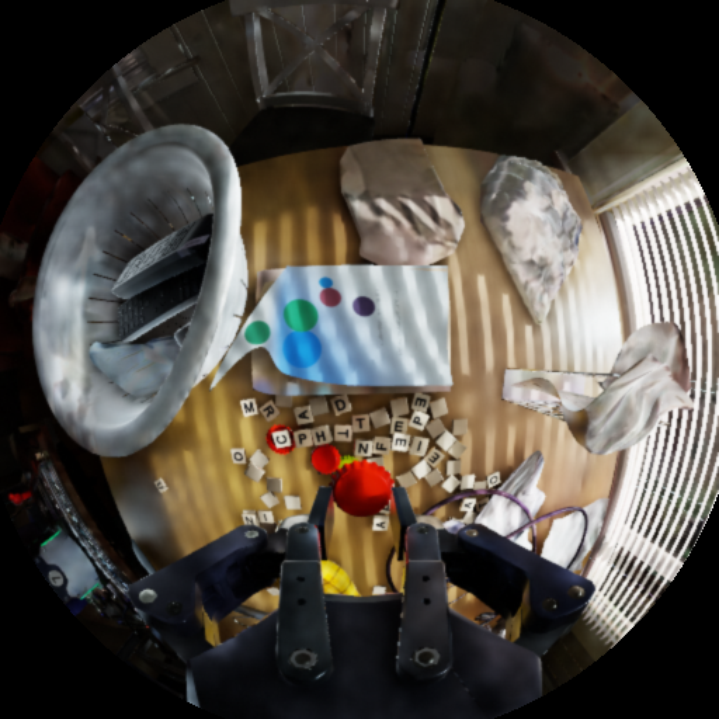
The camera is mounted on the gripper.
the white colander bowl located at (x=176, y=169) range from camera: 15 cm
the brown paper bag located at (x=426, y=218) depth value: 26 cm
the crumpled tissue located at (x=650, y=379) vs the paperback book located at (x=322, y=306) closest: the crumpled tissue
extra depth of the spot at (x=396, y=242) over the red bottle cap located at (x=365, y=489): 13 cm
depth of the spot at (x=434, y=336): 25 cm
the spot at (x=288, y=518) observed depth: 10 cm
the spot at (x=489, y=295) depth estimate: 28 cm
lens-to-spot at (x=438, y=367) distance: 24 cm
